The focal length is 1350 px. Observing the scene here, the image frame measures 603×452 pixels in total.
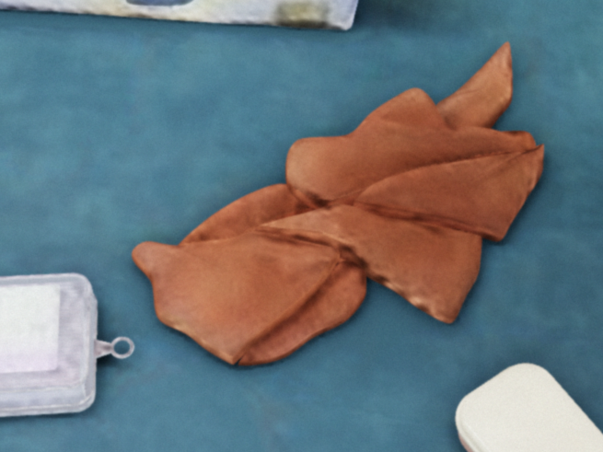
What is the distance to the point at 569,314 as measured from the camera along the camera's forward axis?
25.12 inches

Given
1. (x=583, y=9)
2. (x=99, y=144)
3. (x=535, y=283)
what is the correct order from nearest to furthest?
(x=535, y=283) < (x=99, y=144) < (x=583, y=9)

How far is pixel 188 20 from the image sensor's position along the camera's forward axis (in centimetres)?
73.4

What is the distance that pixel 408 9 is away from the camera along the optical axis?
741 millimetres

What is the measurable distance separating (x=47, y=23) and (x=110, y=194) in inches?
4.69

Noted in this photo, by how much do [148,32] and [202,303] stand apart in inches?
7.17

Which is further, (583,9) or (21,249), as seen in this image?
(583,9)

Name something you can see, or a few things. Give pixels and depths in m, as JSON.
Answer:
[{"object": "orange-brown cloth", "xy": [424, 205], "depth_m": 0.647}]

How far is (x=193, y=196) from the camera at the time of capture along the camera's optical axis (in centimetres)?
67.4

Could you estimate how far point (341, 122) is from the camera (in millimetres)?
699

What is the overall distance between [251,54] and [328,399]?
20.6 centimetres

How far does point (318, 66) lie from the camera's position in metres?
0.72

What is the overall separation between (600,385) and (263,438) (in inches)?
6.20

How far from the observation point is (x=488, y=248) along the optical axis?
0.66m

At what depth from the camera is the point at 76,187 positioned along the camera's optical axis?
67.7 cm

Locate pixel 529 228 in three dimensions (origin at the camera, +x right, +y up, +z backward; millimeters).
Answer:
(113, -1, -664)

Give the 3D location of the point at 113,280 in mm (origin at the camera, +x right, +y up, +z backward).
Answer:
(-90, -26, -648)
